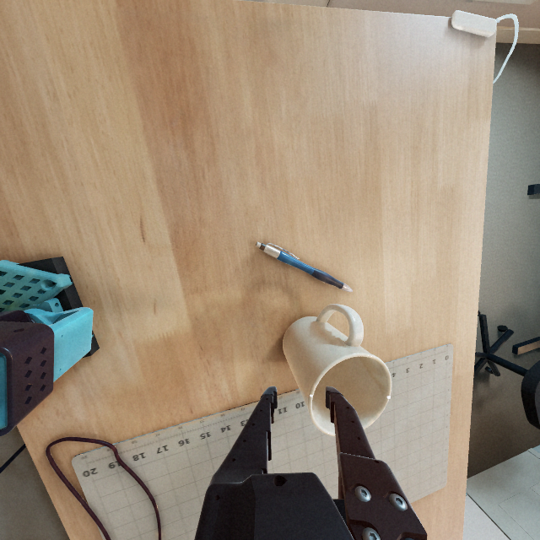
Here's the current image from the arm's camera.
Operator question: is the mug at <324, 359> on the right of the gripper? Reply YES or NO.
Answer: YES
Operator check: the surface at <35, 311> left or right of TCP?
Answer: left
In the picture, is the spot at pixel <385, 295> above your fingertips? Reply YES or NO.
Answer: YES
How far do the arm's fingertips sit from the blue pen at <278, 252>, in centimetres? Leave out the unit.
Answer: 13.7
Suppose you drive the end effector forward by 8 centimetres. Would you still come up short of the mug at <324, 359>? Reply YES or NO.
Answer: NO
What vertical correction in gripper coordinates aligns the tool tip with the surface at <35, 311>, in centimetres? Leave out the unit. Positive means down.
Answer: -4.5
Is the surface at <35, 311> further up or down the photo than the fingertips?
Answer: up
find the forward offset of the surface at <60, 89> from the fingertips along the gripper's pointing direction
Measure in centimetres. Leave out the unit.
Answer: 6.4
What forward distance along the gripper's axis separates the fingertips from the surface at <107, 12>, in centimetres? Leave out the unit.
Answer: 7.1
